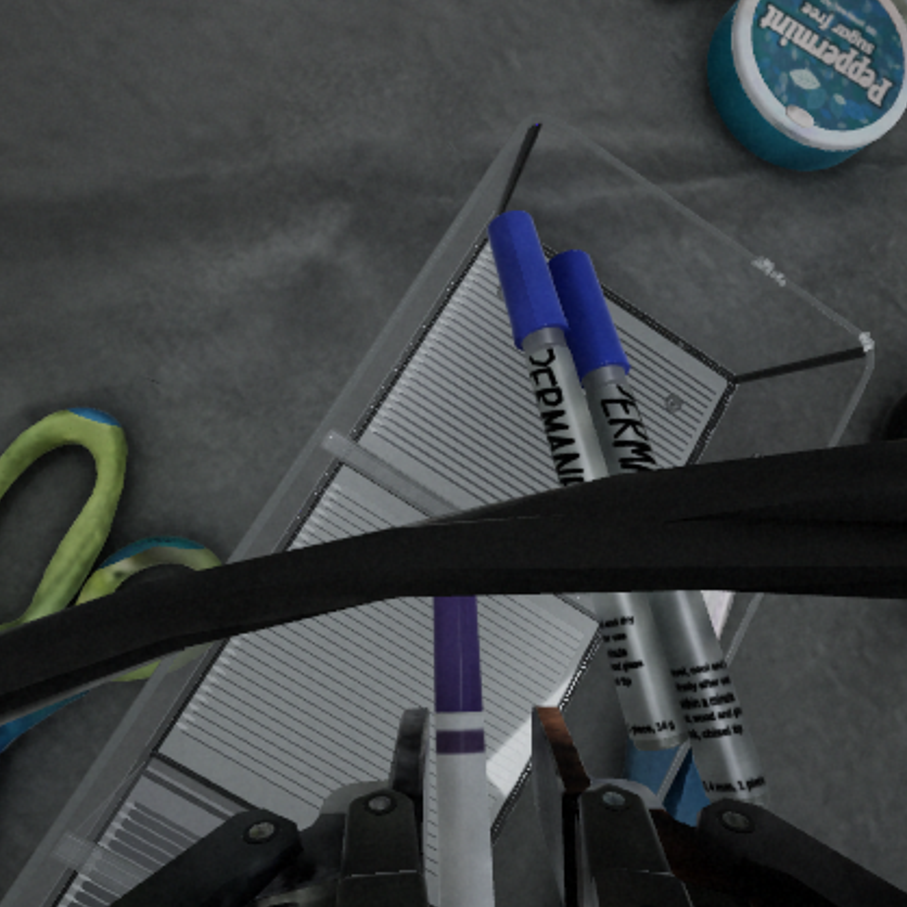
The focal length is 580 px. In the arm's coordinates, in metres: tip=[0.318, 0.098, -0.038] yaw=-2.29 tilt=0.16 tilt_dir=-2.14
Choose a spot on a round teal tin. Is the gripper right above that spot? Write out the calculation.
Round teal tin: pixel (788, 81)
Spot straight below the gripper: (463, 710)
Offset right in the picture ≈ 0.128 m
Offset up in the picture ≈ 0.214 m
Picture right, in the arm's axes = (cos(yaw), sin(yaw)) = (cos(-2.29), sin(-2.29)) = (-0.659, -0.752)
Picture up, in the arm's axes = (-sin(yaw), cos(yaw)) = (0.752, -0.659)
Move = offset right * picture right + offset up * picture up = 0.128 * (-0.659, -0.752) + 0.214 * (0.752, -0.659) = (0.077, -0.237) m
New position = tip + move = (0.318, 0.098) + (0.077, -0.237) = (0.395, -0.139) m
Distance to move = sqrt(0.077^2 + (-0.237)^2) = 0.249 m
Lined up (within 0.02 m)? 0.249 >= 0.02, so no
